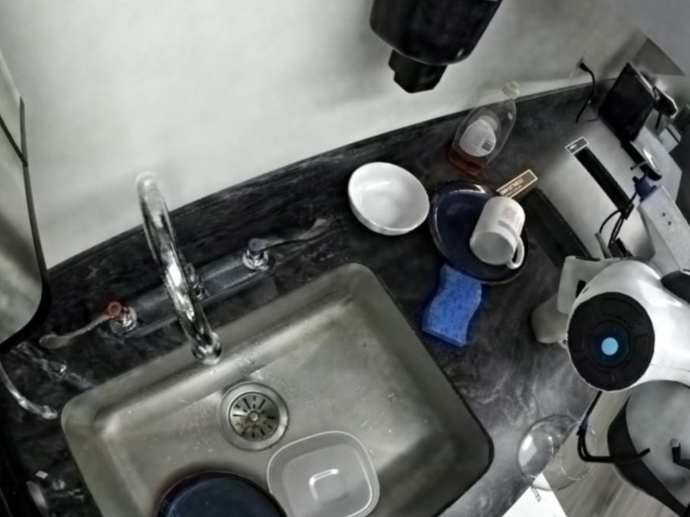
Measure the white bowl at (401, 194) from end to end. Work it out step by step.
Real span: about 13.9 cm
Edges: (357, 168), (416, 227)
Span in the image = sqrt((416 - 357)^2 + (227 - 168)^2) = 83 px
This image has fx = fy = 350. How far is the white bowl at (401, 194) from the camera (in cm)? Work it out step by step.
Distance = focal length * real span / span in the image = 350 * 13.9 / 83 = 58.6 cm
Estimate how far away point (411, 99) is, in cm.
51.2
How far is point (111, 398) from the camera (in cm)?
44.9
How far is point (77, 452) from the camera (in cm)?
35.1
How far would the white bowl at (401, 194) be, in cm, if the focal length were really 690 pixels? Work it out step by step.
Distance = focal length * real span / span in the image = 690 * 13.9 / 83 = 115.6 cm
